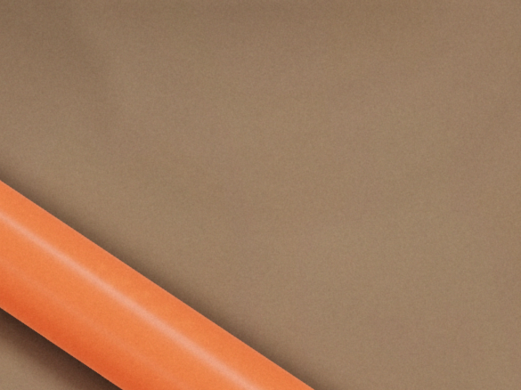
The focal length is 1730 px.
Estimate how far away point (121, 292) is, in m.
0.227
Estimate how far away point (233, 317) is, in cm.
24.4
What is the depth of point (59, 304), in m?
0.227
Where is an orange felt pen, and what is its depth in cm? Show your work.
Position in the image: (115, 303)
Edges: (113, 383), (172, 295)
Size in the image = √((172 - 113)² + (383 - 295)²) = 106 px
Real size ≈ 1.4 cm
Depth = focal length · real size / size in the image = 1730 · 1.4 / 106 = 22.8 cm
